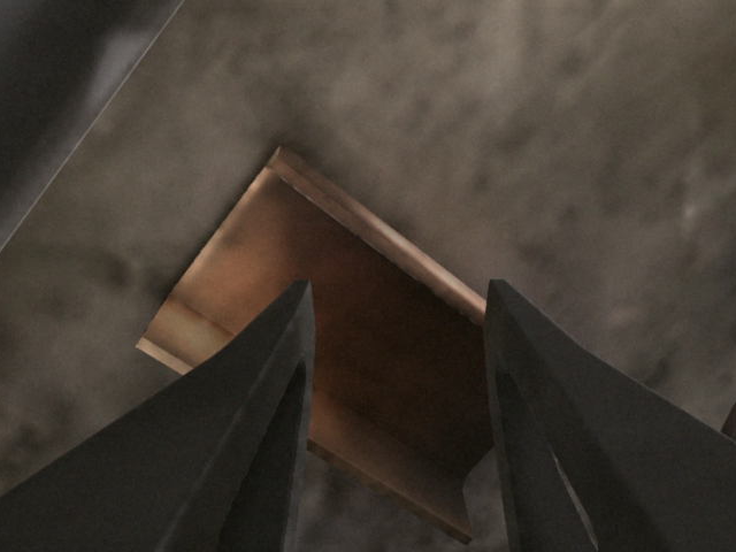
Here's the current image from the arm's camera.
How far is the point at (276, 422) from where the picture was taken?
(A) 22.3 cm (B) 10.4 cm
(B) 10.4 cm
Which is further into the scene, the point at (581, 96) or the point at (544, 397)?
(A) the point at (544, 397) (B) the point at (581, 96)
(B) the point at (581, 96)
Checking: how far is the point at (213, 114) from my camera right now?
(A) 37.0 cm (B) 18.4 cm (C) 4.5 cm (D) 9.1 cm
(B) 18.4 cm
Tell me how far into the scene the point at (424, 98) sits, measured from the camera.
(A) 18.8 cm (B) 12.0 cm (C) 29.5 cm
(A) 18.8 cm
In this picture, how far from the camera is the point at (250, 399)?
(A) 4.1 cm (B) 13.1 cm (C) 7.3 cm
(C) 7.3 cm
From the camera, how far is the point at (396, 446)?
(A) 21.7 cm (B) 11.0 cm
(A) 21.7 cm
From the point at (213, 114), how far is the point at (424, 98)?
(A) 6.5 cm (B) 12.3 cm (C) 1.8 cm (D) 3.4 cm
(A) 6.5 cm
